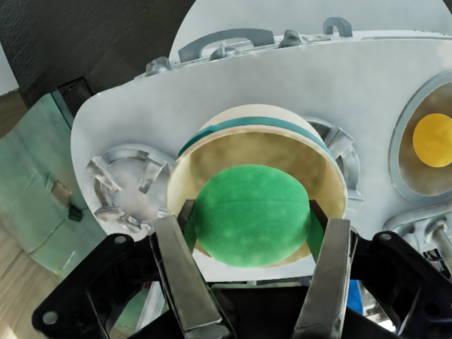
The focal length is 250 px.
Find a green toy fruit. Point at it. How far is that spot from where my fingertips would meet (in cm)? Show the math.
Where the fingertips would meet: at (250, 209), depth ≈ 15.1 cm
Green toy fruit: at (248, 233), depth ≈ 11.5 cm
Ahead = object depth - fingertip depth = 11.5 - 15.1 = -3.6 cm
Right of the fingertips ≈ -0.2 cm
Down from the fingertips ≈ 0.5 cm
Distance = sqrt(ahead^2 + right^2 + down^2) = sqrt((-3.6)^2 + (-0.2)^2 + 0.5^2) = 3.6 cm
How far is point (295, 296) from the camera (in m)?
0.069
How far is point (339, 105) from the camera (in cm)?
20.8
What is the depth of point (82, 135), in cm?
24.5
